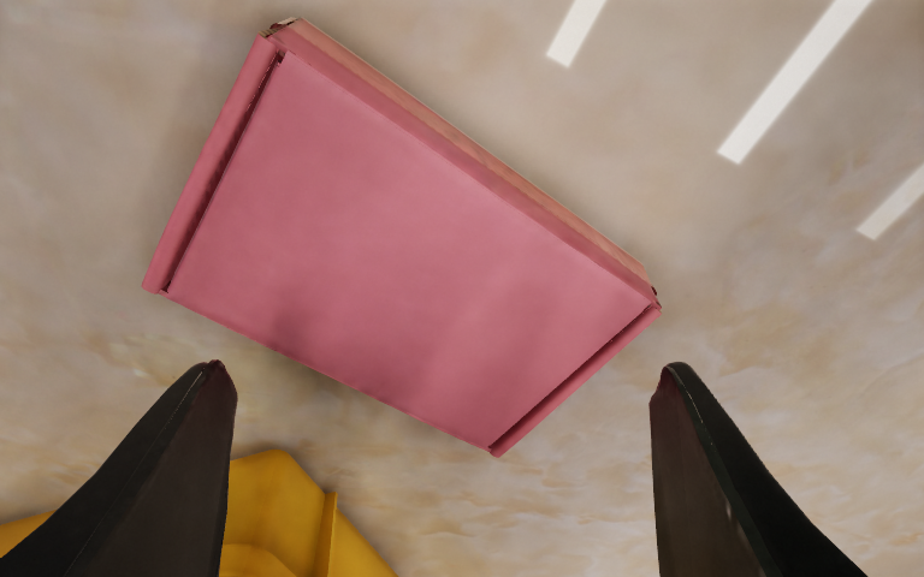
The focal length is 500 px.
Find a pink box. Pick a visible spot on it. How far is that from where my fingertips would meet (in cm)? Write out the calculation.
Where the fingertips would meet: pixel (440, 411), depth ≈ 10.7 cm
Pink box: pixel (384, 292), depth ≈ 14.3 cm
Ahead = object depth - fingertip depth = 14.3 - 10.7 = 3.6 cm
Right of the fingertips ≈ -1.7 cm
Down from the fingertips ≈ -2.5 cm
Distance = sqrt(ahead^2 + right^2 + down^2) = sqrt(3.6^2 + (-1.7)^2 + (-2.5)^2) = 4.7 cm
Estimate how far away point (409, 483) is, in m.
0.232
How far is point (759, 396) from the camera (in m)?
0.205
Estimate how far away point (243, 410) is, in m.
0.204
